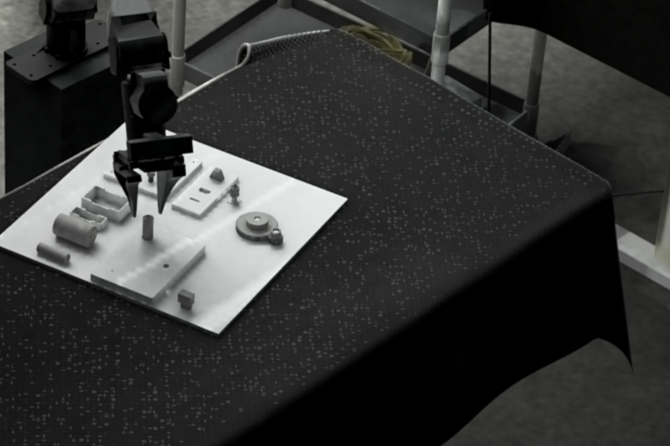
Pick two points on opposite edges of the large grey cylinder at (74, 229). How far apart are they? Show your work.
Physical size ≈ 6.5 cm
Endpoints: (53, 221), (95, 238)
Apparent size = √((95 - 53)² + (238 - 221)²) = 45 px
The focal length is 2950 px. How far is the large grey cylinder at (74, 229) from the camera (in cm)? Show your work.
Distance = focal length × physical size / apparent size = 2950 × 6.5 / 45 = 426.1 cm
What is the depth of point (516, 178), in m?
4.53
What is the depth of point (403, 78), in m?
4.72
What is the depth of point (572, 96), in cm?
612.5
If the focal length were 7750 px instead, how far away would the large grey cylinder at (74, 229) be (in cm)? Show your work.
Distance = focal length × physical size / apparent size = 7750 × 6.5 / 45 = 1119.4 cm
